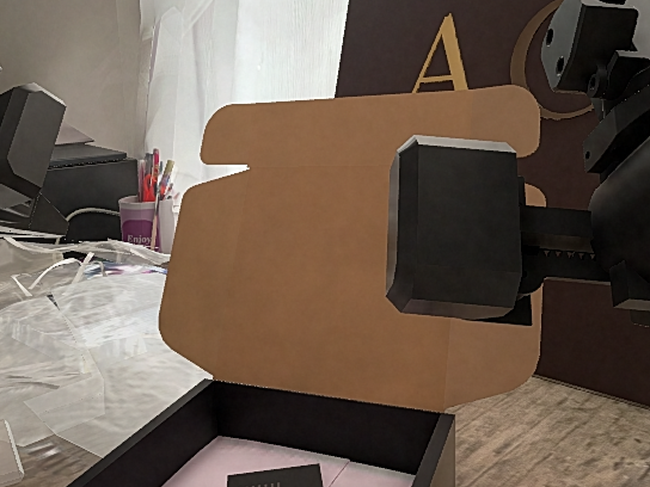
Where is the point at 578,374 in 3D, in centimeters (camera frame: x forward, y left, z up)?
(50.0, -19.4, -10.0)

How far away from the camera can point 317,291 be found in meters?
0.41

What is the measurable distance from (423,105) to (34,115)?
239 millimetres

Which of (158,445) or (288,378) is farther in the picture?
(288,378)

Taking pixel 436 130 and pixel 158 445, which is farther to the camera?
pixel 436 130

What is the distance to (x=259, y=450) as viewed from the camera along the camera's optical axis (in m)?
0.40

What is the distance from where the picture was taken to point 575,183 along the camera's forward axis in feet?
1.69

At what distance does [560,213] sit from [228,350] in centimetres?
25.6

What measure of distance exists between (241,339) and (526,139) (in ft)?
0.71

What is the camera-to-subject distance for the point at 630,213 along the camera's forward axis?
0.20 meters

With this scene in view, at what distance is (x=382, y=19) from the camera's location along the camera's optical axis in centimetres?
66.5

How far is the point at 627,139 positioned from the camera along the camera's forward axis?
0.679ft

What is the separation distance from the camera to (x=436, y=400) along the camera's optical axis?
0.36 m

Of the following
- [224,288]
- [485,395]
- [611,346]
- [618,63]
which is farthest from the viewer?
[611,346]

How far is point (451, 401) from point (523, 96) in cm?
18.9

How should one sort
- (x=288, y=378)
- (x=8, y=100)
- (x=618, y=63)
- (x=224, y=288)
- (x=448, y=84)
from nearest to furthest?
(x=618, y=63)
(x=8, y=100)
(x=288, y=378)
(x=224, y=288)
(x=448, y=84)

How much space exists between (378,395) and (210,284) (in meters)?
0.14

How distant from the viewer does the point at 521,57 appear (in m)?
0.55

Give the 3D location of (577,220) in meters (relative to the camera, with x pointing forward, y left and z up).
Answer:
(0.219, -0.085, 0.008)

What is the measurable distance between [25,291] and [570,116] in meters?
0.52

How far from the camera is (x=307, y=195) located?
16.94 inches

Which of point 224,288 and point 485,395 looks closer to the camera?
point 485,395

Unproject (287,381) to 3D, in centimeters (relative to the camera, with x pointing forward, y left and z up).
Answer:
(39.7, 2.4, -8.7)
